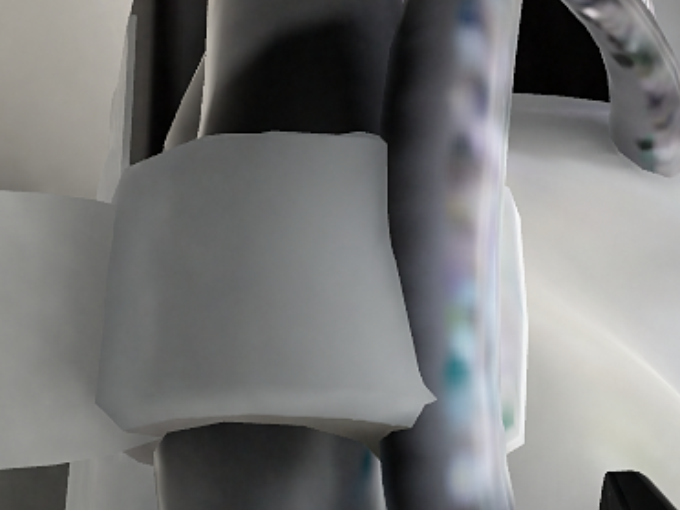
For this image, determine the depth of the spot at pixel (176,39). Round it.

approx. 19 cm

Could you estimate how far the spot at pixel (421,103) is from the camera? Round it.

approx. 8 cm

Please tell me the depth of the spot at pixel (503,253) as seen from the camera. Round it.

approx. 9 cm

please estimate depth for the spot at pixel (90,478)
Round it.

approx. 18 cm

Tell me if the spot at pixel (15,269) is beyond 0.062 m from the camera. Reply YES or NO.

YES

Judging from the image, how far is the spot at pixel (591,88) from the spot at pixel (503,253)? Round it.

approx. 11 cm

